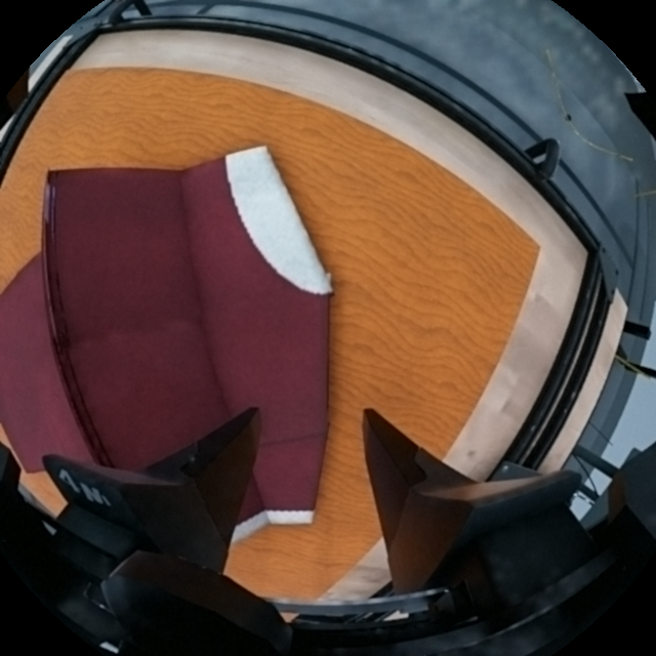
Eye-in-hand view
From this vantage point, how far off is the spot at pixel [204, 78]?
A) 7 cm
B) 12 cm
B
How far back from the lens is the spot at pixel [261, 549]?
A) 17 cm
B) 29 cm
A
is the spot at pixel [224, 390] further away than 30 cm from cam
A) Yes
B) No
B
